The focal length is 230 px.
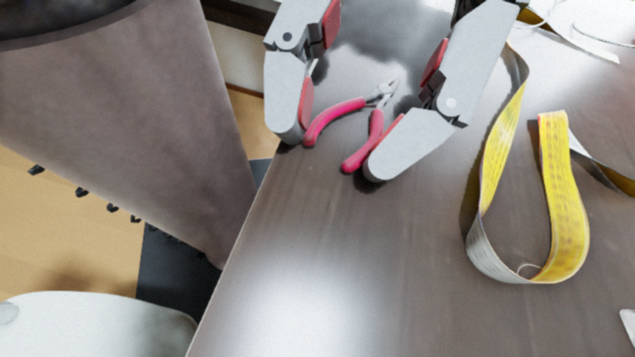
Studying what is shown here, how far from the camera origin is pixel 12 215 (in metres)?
0.834

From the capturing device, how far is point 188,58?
142mm

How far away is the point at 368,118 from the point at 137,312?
462mm

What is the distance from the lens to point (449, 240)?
0.153 meters

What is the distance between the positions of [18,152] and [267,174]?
146 millimetres

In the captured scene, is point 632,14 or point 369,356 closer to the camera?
point 369,356

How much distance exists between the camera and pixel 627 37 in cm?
31.4

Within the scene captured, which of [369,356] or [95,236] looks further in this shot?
[95,236]

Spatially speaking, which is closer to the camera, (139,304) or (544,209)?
(544,209)

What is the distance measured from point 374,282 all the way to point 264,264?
0.212 feet

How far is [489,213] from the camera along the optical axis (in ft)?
0.543

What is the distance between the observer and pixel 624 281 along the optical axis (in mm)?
153

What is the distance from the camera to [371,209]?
157 mm

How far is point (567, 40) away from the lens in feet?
0.957

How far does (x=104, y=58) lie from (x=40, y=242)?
1146mm

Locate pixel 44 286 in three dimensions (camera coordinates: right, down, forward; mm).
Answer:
(-882, 348, 748)

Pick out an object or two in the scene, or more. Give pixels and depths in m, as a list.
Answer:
- red handled pliers (341,108): 0.182 m
- yellow tape measure (565,190): 0.174 m

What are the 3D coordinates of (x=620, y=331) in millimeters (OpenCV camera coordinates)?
(180, 91, 138)
